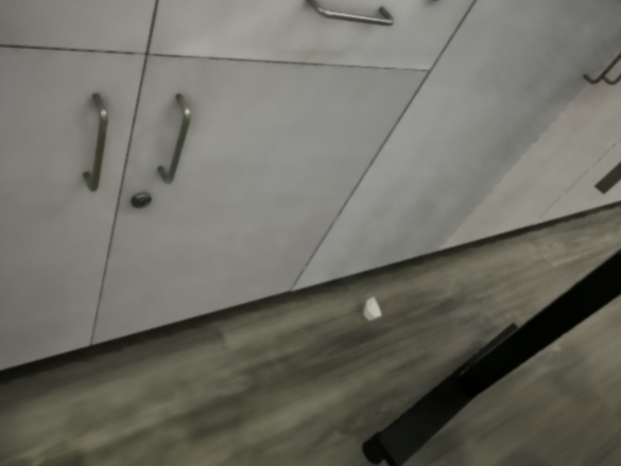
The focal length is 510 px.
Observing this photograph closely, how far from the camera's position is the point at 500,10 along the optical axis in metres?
0.675

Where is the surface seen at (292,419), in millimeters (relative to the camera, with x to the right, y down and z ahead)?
(-36, 376, 1026)

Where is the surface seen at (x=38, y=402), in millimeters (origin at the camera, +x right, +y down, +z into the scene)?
(-460, 288, 869)

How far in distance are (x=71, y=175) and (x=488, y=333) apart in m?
1.206

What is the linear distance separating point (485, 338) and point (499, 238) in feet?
1.564

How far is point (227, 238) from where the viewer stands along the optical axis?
789 mm

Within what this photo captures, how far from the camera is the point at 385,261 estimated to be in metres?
1.226

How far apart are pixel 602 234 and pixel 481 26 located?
172.3cm

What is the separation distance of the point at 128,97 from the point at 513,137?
2.592ft

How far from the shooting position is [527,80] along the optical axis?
0.864 m

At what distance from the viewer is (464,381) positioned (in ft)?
3.633

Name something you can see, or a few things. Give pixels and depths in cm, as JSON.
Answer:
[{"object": "cabinet door", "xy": [202, 160], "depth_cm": 62.1}]

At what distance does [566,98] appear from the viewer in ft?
3.289

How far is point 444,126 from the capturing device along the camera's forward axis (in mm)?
848

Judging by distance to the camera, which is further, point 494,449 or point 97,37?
point 494,449

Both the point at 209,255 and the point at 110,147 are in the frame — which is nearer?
the point at 110,147

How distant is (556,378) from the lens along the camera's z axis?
140.9 cm
